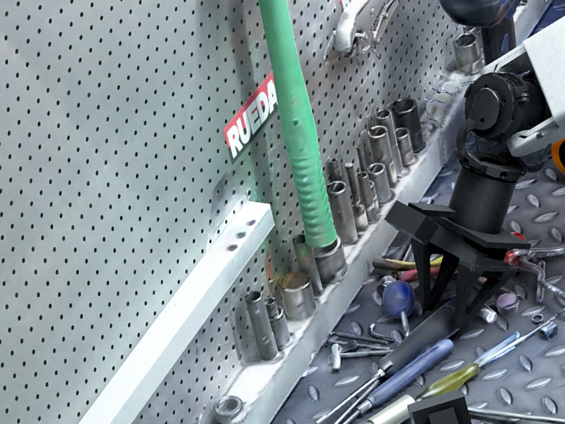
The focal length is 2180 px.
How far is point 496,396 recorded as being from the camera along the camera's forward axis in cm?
208.5

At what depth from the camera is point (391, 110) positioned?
92.38 inches

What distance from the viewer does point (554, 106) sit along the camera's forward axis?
2.055 metres

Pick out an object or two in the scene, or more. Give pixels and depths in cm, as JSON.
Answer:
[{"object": "blue stubby screwdriver", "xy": [402, 308], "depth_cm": 218.8}, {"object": "steel socket", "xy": [364, 189], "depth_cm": 225.6}]

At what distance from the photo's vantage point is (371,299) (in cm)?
223.7

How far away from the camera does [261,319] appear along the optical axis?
210.3 centimetres

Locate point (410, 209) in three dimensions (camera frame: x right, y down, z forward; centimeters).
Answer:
(12.1, -0.2, 207.0)

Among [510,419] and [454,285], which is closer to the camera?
[510,419]

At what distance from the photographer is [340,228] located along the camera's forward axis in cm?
224.6

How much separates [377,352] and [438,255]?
0.160 meters

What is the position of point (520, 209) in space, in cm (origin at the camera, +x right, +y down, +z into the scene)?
(25.3, -0.3, 231.1)

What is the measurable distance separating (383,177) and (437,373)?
258mm

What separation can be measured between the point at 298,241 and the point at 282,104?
18.2cm

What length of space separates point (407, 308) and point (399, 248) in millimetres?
121

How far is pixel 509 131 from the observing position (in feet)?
6.813

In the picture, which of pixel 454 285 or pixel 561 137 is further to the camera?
pixel 454 285

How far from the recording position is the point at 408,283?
88.42 inches
